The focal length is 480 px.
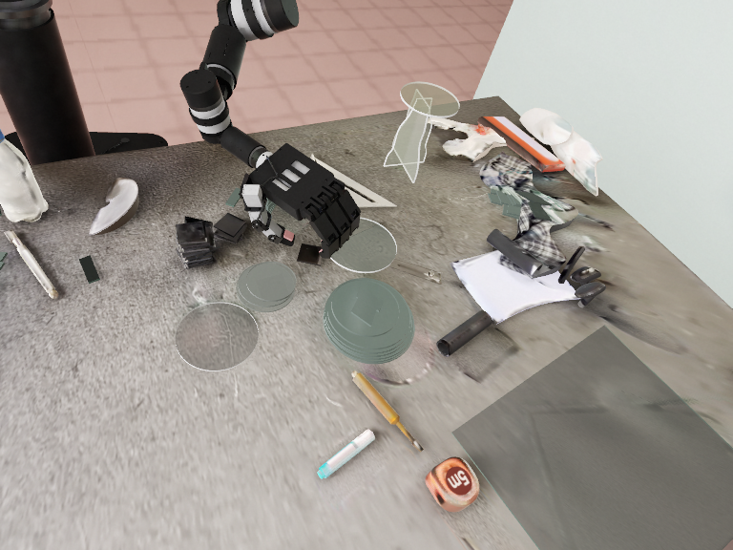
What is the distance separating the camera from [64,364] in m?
0.80

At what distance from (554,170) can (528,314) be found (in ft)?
1.89

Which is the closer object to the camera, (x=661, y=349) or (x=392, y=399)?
(x=392, y=399)

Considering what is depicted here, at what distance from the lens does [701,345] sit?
43.64 inches

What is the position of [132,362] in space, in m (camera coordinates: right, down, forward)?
(-0.402, 0.150, 0.820)

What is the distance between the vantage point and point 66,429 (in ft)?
2.41

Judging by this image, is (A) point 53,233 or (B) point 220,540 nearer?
(B) point 220,540

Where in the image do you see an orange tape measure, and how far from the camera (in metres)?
(460, 485), 0.751 metres

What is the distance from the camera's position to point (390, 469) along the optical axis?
2.597ft

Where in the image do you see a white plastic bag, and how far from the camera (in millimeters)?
[552,129], 1414 millimeters

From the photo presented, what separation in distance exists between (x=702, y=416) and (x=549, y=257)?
0.45 meters

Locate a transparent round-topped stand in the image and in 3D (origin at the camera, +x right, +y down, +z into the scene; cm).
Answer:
(420, 99), at (13.0, -42.2, 115.2)

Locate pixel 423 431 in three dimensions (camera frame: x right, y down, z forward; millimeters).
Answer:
(100, 276, 844)

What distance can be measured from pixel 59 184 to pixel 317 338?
663 millimetres

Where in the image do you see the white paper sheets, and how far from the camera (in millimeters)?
(513,287), 1098 millimeters

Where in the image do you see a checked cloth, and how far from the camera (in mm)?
(512, 176), 1352 mm

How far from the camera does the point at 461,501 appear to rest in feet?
2.41

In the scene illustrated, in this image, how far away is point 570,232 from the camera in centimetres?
127.6

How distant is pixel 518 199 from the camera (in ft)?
4.20

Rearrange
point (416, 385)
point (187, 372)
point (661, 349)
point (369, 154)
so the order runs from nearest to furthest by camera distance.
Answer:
point (187, 372)
point (416, 385)
point (661, 349)
point (369, 154)

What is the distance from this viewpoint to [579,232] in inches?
50.53

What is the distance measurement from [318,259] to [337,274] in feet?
0.18
